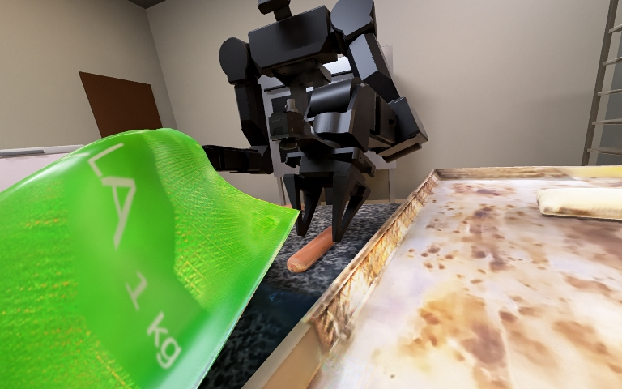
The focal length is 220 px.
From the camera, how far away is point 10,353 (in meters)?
0.071

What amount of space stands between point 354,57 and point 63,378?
2.305 feet

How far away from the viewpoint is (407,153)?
21.40 inches

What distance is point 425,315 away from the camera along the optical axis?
0.165m

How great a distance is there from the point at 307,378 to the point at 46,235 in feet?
0.468

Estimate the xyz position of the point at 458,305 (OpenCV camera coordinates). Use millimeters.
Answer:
(114, 85, 170)

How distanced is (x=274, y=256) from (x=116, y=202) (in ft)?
0.265

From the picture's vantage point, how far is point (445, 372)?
0.414 feet

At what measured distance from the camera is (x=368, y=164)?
261 millimetres

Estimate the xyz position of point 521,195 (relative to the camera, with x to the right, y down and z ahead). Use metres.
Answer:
(0.350, 0.002, 0.369)

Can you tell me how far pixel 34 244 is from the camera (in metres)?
0.086

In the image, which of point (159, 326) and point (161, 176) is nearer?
point (159, 326)

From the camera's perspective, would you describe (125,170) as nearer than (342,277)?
Yes

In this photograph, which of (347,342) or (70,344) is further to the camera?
(347,342)

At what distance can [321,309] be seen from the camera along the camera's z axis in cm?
15.7

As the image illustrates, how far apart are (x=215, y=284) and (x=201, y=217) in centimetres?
4.0

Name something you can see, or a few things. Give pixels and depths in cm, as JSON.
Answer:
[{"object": "rolled dough pastry", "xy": [608, 198], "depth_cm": 25.6}]

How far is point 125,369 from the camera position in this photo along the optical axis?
0.264ft
